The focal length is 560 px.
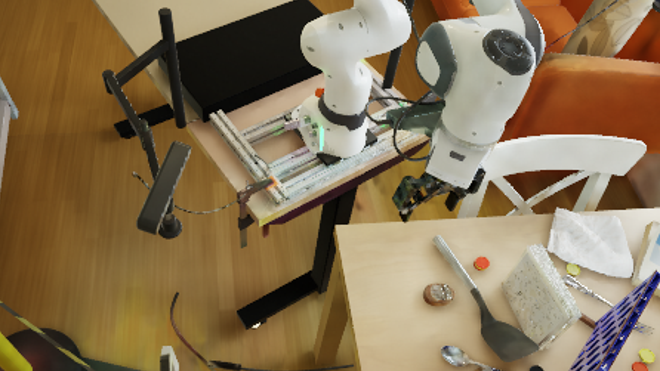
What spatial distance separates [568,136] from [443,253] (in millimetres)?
422

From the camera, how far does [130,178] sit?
7.626 feet

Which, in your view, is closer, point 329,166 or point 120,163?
point 329,166

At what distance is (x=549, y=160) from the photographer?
1.450 metres

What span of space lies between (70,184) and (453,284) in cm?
169.1

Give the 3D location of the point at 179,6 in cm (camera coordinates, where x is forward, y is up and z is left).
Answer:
(187.9, 60.2, 50.8)

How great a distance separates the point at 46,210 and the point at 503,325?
179.6cm

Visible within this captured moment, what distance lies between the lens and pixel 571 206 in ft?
8.190

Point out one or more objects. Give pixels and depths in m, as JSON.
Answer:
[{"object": "chair", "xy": [592, 163], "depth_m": 1.462}, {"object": "white cloth", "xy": [595, 249], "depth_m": 1.387}]

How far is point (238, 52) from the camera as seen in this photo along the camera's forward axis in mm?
1672

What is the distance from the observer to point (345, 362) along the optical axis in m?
1.933

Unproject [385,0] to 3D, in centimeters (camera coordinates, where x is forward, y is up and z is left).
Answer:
(118.9, 37.9, -11.1)

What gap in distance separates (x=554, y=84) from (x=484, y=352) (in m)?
1.153

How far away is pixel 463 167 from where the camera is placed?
795 millimetres

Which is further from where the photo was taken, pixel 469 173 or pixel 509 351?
pixel 509 351

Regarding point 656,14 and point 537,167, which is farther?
point 656,14

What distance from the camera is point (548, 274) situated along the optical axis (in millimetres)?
1160

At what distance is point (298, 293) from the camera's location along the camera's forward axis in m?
2.006
